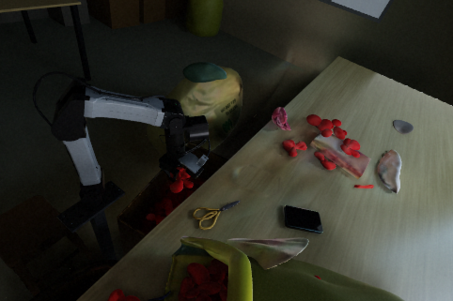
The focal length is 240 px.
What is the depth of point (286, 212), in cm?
98.3
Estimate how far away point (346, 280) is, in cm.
68.8
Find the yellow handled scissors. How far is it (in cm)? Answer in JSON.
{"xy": [229, 205], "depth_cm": 95.9}
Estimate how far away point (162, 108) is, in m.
0.61
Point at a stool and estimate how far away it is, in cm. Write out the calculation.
Location: (40, 233)
Endpoints: (9, 209), (57, 269)
Apparent size = √((57 − 9)² + (269 − 209)²) = 77 px
Real size ≈ 37.2 cm
Depth = focal length × real size ÷ apparent size = 240 × 37.2 ÷ 77 = 115.9 cm
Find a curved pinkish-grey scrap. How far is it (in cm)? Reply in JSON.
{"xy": [391, 177], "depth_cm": 123.2}
